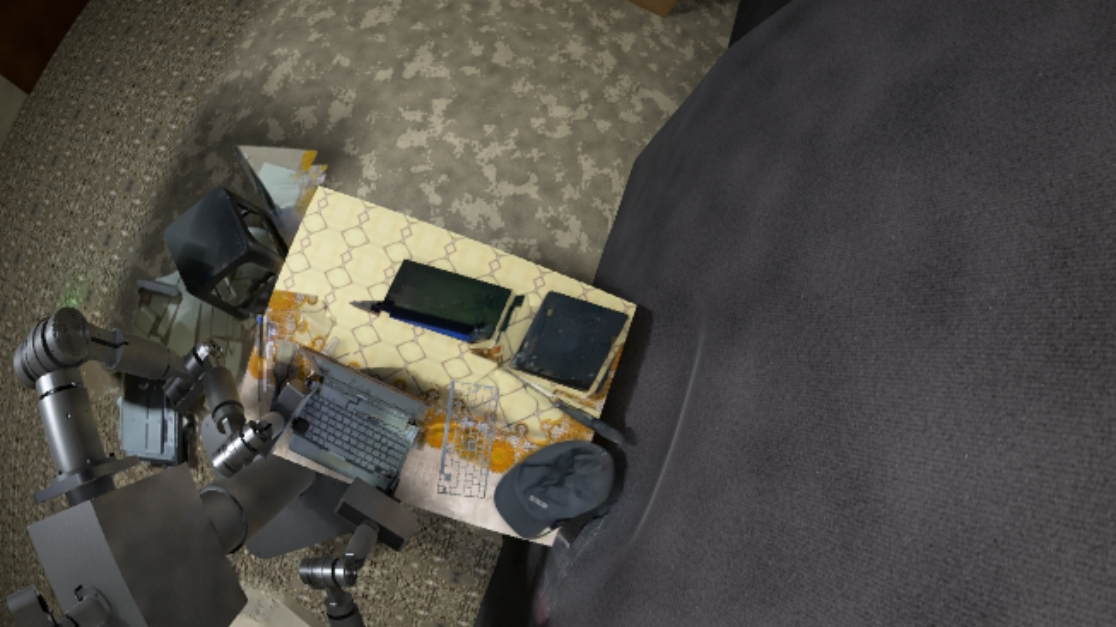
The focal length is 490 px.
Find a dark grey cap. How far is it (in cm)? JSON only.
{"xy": [563, 477], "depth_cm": 110.2}
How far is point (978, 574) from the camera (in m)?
0.311
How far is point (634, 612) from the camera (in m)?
0.789
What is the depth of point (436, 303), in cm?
103.4
